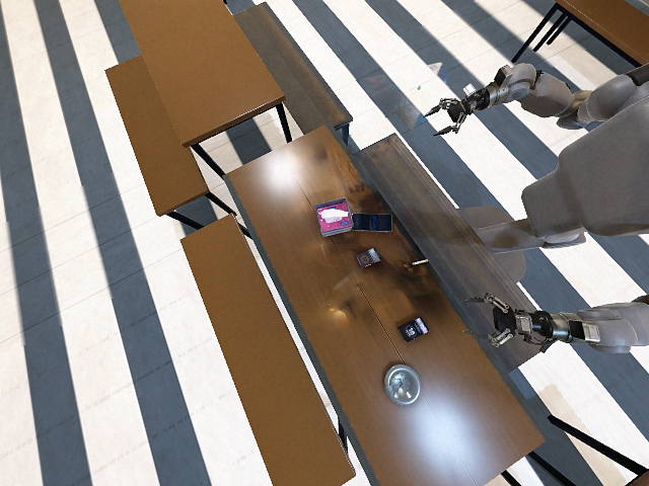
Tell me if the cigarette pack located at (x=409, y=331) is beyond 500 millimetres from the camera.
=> Yes
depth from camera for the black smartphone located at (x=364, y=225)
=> Relative to the camera, the black smartphone located at (x=364, y=225) sits at a depth of 854 millimetres.
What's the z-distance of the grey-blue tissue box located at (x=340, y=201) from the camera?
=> Looking through the camera, the grey-blue tissue box located at (x=340, y=201) is about 829 millimetres away.
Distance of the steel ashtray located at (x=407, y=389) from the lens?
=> Relative to the camera, the steel ashtray located at (x=407, y=389) sits at a depth of 708 millimetres.
